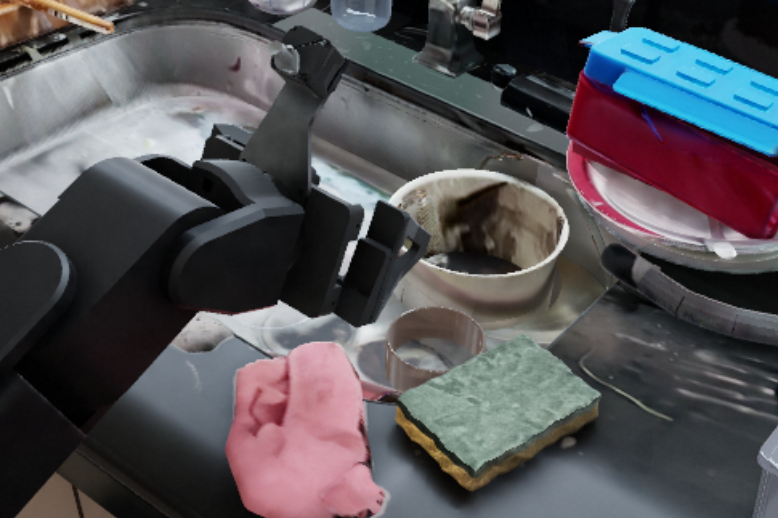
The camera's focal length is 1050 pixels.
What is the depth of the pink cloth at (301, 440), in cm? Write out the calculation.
Real span ≈ 8.1 cm
Edges: (226, 457), (365, 427)
Apparent span = √((365 - 226)² + (457 - 427)²) = 142 px
Depth = focal length · real span / apparent span = 1050 · 8.1 / 142 = 59.9 cm
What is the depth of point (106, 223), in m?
0.458
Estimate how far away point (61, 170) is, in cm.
98.3
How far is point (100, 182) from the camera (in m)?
0.471
